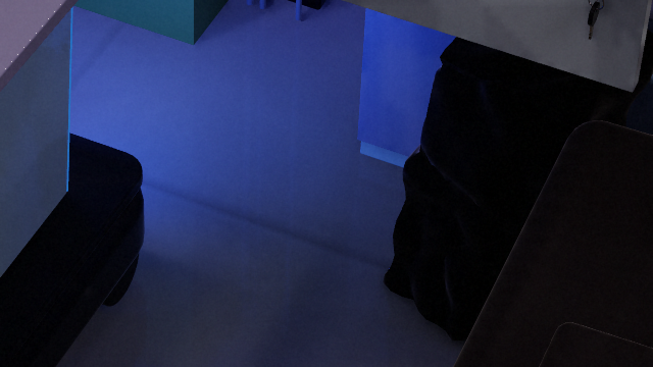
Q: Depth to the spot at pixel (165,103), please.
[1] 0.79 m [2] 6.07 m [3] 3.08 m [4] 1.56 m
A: 3
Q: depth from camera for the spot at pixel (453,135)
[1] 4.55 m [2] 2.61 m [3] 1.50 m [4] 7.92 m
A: 2
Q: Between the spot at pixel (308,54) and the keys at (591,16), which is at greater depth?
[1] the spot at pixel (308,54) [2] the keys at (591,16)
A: 1
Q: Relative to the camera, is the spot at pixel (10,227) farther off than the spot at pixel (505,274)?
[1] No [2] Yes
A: 2
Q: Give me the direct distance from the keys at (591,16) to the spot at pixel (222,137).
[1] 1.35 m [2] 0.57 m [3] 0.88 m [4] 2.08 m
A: 3
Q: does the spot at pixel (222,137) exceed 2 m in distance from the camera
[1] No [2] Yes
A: 2
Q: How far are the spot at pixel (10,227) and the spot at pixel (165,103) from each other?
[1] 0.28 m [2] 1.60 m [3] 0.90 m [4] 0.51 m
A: 4
